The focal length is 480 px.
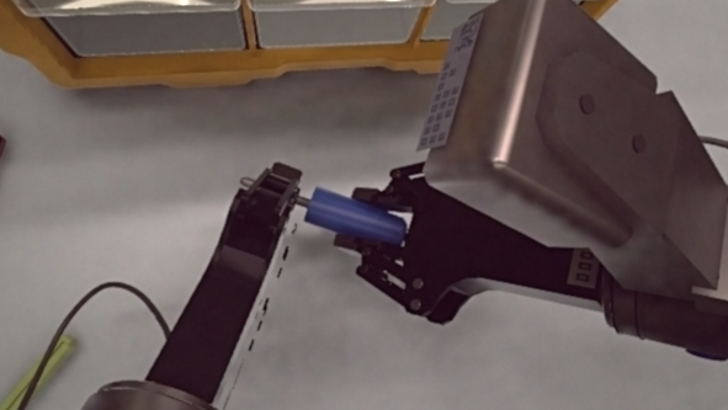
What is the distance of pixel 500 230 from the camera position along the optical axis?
0.219 metres

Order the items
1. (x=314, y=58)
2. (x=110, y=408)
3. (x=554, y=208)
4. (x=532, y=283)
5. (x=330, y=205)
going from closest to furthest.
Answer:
(x=554, y=208), (x=110, y=408), (x=532, y=283), (x=330, y=205), (x=314, y=58)

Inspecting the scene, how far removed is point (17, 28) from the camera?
267 millimetres

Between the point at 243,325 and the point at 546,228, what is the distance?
13.4 cm

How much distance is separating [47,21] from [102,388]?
0.792 ft

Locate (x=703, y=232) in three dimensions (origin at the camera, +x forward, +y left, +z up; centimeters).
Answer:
(12.7, -9.2, -0.7)

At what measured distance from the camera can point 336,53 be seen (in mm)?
355

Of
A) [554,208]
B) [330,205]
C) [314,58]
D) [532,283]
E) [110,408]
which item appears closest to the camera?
[554,208]

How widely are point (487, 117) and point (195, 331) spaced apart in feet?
0.480

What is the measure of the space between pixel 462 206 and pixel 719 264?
0.371ft

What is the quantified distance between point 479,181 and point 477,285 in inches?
5.80

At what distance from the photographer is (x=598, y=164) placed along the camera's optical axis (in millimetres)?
92

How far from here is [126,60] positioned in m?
0.332

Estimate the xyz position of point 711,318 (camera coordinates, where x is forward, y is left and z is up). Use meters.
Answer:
(0.159, -0.117, -0.038)

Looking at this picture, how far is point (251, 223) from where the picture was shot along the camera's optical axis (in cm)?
23.3

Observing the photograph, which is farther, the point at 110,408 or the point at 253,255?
the point at 253,255

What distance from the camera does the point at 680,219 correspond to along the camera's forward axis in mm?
114

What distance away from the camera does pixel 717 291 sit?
138mm

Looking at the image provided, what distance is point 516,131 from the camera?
88 mm

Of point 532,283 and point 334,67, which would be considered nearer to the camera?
point 532,283

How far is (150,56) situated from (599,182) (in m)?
0.326

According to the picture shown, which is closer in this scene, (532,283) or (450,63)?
(450,63)

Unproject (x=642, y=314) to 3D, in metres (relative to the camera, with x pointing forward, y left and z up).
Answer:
(0.175, -0.103, -0.041)
